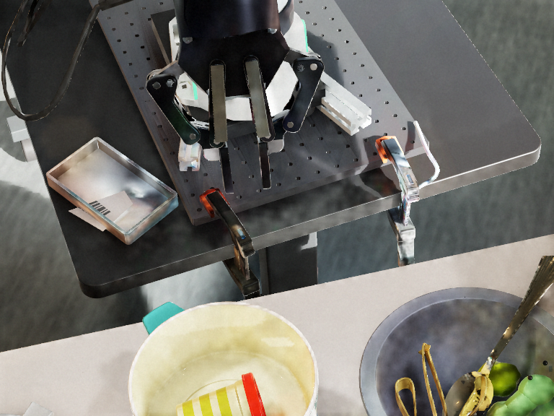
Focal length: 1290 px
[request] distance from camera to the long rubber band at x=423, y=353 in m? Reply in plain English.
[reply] Looks like 0.96 meters.
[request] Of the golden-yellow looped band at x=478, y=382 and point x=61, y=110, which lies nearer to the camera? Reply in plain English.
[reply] It's the golden-yellow looped band at x=478, y=382.
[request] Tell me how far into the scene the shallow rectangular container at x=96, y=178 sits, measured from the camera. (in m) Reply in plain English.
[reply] I'd say 1.59 meters.
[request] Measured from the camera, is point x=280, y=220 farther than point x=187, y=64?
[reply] Yes.
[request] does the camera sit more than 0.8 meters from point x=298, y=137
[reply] Yes.
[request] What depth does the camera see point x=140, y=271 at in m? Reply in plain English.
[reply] Roughly 1.49 meters.
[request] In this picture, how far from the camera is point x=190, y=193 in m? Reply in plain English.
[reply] Roughly 1.55 meters.
